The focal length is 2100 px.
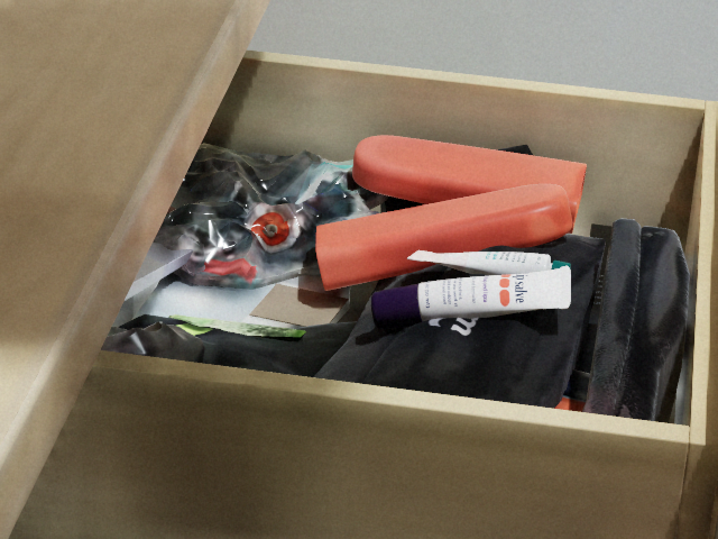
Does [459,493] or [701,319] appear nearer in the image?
[459,493]

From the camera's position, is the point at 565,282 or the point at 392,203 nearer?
the point at 565,282

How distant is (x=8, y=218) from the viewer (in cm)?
58.1

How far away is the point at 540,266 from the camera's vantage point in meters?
0.89

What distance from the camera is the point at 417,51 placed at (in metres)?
1.94

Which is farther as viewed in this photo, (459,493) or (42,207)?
(459,493)

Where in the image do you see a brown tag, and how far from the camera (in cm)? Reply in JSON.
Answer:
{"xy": [303, 307], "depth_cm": 94.7}

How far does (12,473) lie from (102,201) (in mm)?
129

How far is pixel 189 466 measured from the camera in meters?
0.78

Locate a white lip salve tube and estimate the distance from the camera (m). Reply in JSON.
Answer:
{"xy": [513, 289], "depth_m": 0.860}

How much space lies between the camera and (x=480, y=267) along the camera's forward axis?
0.90 m

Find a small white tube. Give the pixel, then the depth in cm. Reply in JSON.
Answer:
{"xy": [506, 263], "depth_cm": 89.5}

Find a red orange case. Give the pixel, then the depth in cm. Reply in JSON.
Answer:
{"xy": [521, 222], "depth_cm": 93.1}

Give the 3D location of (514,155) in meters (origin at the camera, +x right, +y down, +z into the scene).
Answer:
(0.075, -0.055, 1.007)

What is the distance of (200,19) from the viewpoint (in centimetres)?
72.7

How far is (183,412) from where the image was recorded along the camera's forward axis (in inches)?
30.19

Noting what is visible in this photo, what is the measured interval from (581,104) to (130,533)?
0.35 m

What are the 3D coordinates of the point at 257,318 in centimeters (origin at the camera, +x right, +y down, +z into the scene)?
(-4.5, 2.2, 93.7)

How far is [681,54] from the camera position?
191.3cm

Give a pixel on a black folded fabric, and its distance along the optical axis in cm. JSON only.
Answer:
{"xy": [636, 362], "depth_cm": 80.9}

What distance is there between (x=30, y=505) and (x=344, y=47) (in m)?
1.20

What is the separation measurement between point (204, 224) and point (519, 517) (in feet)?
0.89
